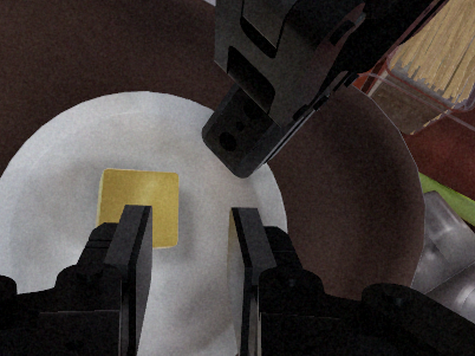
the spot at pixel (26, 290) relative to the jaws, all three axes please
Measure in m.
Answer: 0.052 metres to the left, then 0.028 metres down, then 0.032 metres forward.
